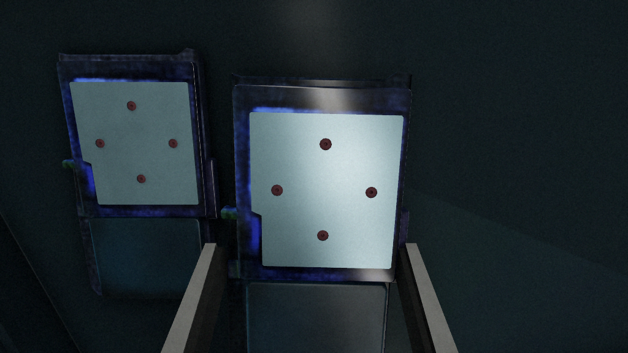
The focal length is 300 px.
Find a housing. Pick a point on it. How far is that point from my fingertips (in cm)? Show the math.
Where the fingertips would meet: pixel (310, 256), depth ≈ 11.5 cm
Housing: pixel (122, 173), depth ≈ 13.7 cm
Forward = object depth − fingertip depth = 13.7 − 11.5 = 2.2 cm
Right of the fingertips ≈ -8.6 cm
Down from the fingertips ≈ -3.2 cm
Distance = √(forward² + right² + down²) = √(2.2² + (-8.6)² + (-3.2)²) = 9.4 cm
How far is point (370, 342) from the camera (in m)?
0.116
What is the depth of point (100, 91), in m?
0.128
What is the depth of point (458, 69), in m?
0.140
